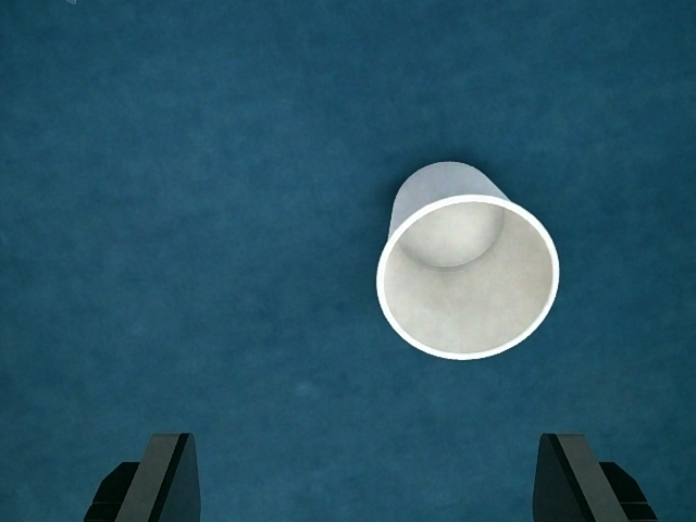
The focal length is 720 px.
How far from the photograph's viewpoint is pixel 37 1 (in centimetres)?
33.0

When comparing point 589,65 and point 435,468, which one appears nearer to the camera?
point 589,65

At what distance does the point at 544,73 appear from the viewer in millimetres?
339

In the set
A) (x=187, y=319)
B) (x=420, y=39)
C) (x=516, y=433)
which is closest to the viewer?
(x=420, y=39)

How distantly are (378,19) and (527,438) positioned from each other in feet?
0.825

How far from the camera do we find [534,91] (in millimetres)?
342

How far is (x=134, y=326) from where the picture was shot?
397mm

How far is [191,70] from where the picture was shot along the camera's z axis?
34.1cm

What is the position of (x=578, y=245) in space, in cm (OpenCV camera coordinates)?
(11.9, -0.8, 37.3)

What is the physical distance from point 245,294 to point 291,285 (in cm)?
2.6

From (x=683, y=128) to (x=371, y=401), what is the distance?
0.715ft

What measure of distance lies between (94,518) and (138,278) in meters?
0.281

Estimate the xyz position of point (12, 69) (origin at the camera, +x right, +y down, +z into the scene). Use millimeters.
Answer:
(-159, -91, 342)

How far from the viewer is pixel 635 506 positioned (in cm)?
11.8

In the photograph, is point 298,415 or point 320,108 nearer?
point 320,108

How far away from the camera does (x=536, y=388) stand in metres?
0.409

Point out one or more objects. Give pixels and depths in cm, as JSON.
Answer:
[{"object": "white paper cup", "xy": [454, 272], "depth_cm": 36.7}]

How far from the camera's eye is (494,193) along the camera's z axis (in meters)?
0.301
